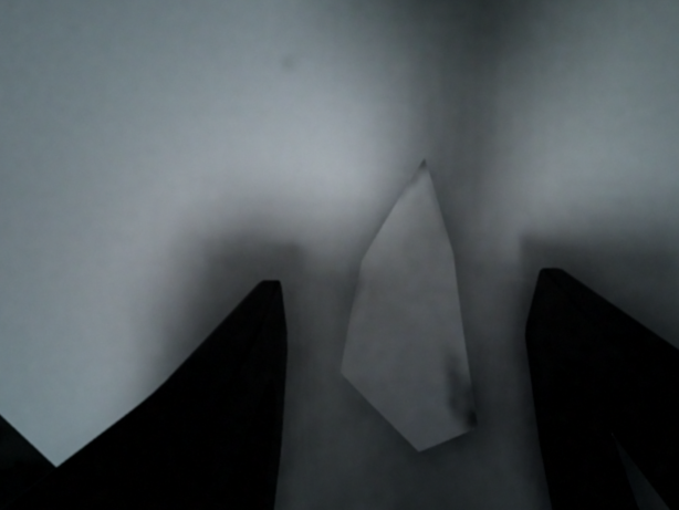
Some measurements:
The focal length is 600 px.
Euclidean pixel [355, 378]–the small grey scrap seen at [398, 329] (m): 0.011
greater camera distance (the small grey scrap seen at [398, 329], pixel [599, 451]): small grey scrap seen at [398, 329]
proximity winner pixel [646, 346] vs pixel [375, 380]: pixel [646, 346]
